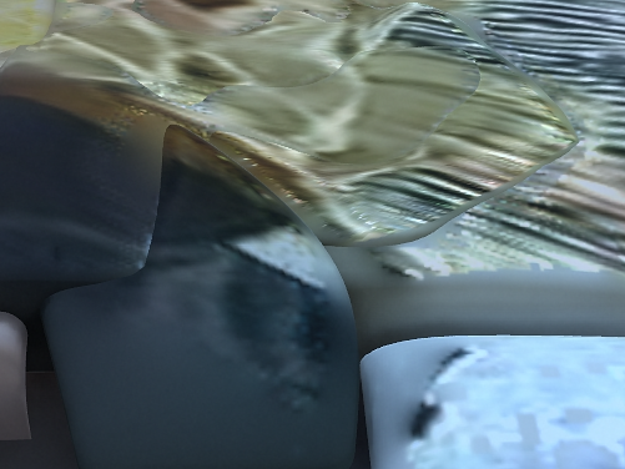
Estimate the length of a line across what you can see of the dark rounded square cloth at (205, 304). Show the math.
Actual span: about 13.7 cm
Opposite edges: (40, 311), (350, 299)
Span in the image = sqrt((350 - 40)^2 + (311 - 299)^2) = 310 px
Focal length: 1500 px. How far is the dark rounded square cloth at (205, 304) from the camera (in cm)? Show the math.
Depth = focal length * actual span / span in the image = 1500 * 13.7 / 310 = 66.3 cm
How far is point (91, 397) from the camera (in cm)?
63.4
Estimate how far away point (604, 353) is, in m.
0.662
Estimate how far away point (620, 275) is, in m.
0.716
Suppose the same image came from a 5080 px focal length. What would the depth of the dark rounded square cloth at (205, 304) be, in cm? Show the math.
Depth = focal length * actual span / span in the image = 5080 * 13.7 / 310 = 224.5 cm
